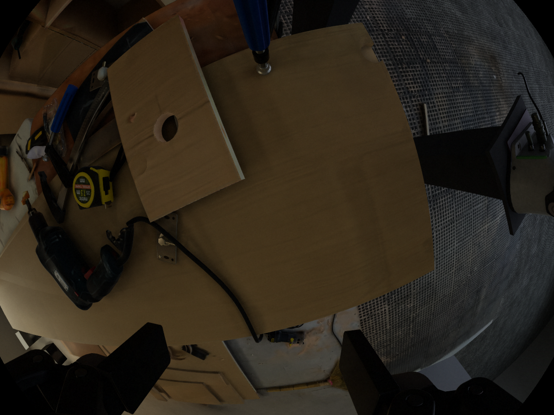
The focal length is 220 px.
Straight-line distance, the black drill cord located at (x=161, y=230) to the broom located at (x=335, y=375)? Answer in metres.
1.869m.
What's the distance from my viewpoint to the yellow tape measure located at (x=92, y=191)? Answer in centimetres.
23.2cm.
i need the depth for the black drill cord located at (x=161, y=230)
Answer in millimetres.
261mm.
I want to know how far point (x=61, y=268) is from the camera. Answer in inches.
9.6in.
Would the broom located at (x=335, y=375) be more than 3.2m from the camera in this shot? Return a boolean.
False
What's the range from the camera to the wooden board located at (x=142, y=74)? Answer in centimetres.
21.7cm.
